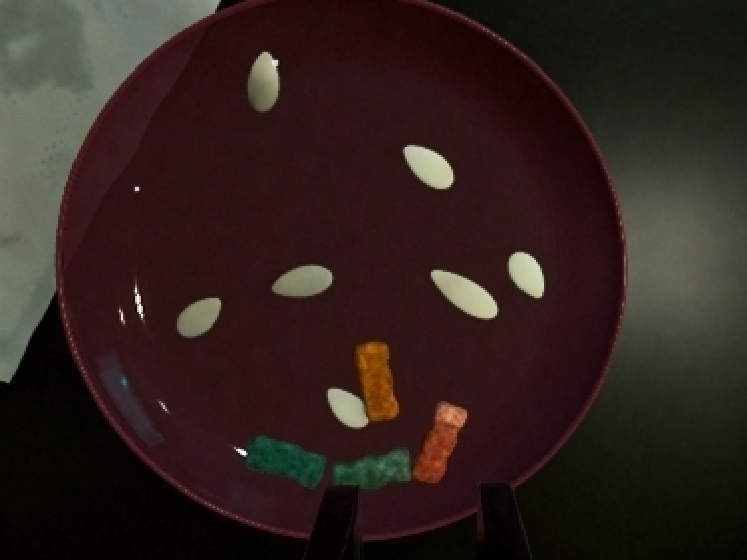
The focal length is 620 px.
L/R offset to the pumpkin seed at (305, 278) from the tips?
4.1 centimeters left.

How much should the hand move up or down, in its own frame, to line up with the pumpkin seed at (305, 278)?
3.1 centimeters up.

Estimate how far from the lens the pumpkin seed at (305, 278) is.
21.8 centimeters.

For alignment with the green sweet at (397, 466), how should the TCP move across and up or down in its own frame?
0.9 centimeters left and 3.9 centimeters down.

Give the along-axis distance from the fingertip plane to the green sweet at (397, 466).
9.7 centimeters.

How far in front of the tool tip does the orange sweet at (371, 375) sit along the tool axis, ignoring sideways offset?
9.8 centimeters.

